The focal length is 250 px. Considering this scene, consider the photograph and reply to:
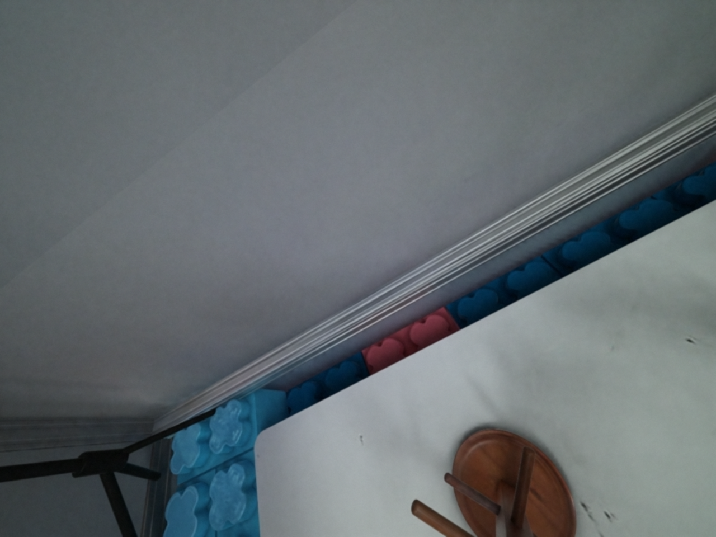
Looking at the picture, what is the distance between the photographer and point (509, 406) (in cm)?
41.5

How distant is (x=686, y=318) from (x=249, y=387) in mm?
907

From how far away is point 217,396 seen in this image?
0.74m

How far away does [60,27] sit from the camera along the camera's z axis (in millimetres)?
213

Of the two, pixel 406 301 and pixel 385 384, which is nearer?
pixel 385 384

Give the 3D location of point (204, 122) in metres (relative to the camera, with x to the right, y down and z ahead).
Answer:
(-0.176, -0.168, 0.293)

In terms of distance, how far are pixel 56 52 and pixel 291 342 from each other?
63.6 centimetres

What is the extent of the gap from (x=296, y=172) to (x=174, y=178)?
0.15 meters

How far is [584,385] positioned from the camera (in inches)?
15.28

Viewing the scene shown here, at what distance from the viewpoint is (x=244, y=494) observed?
59.9 cm

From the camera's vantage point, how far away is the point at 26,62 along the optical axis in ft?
0.72

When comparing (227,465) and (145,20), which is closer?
(145,20)

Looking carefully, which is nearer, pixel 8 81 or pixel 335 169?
pixel 8 81

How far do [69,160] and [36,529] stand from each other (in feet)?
2.60

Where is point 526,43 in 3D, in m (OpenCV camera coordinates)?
(0.228, -0.304, 0.345)

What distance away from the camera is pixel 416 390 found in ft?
1.59

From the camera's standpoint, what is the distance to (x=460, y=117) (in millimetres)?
394

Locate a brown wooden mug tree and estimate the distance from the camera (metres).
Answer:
[510, 494], 0.311 metres
